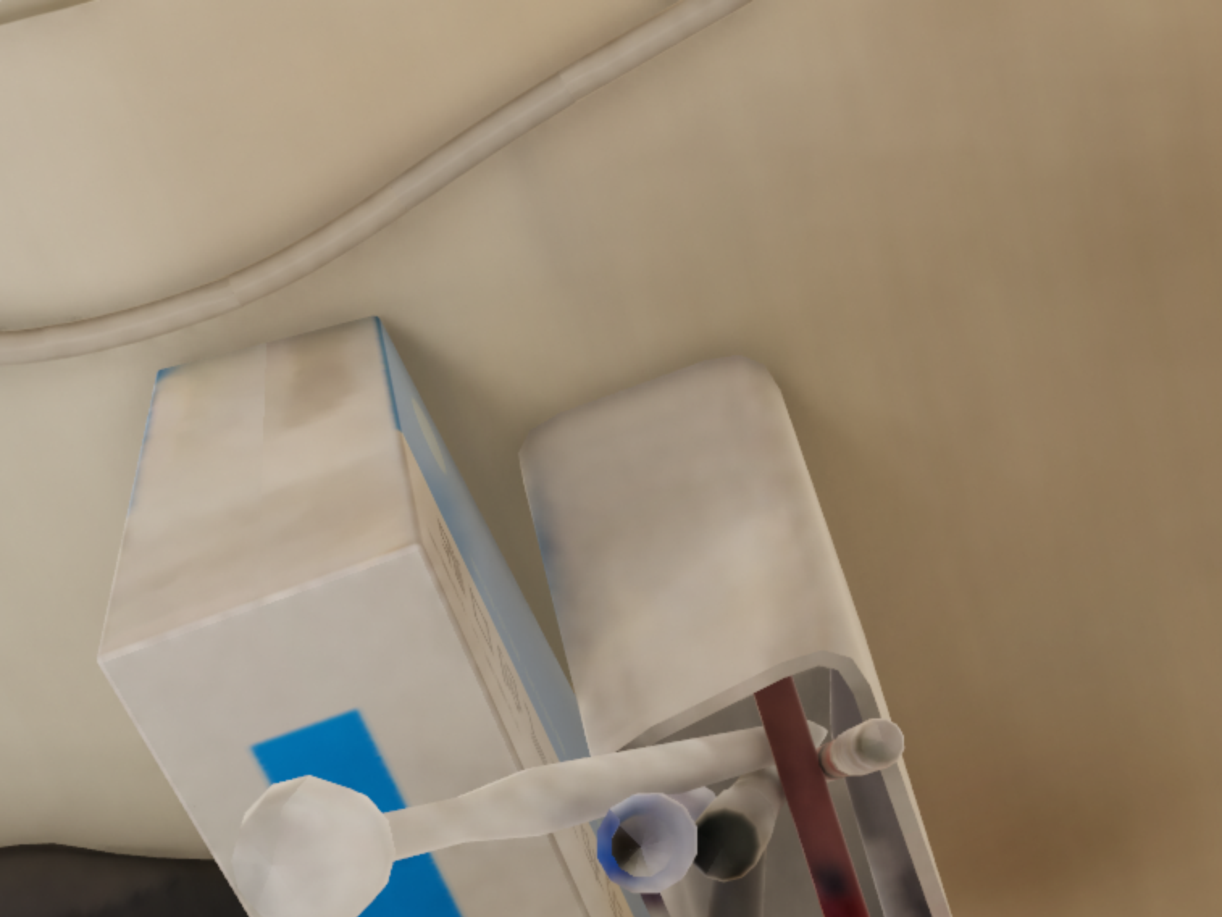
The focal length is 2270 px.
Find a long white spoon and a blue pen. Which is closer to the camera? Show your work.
Long white spoon: pixel (310, 851), depth ≈ 23.2 cm
Blue pen: pixel (652, 830), depth ≈ 28.8 cm
Compare the depths: 23.2 < 28.8
Closer: long white spoon
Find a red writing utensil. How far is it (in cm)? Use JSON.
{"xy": [836, 859], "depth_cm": 39.5}
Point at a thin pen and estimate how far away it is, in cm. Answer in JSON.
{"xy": [857, 748], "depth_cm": 32.3}
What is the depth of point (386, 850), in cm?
24.0
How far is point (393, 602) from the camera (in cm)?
34.5
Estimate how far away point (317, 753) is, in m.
0.356
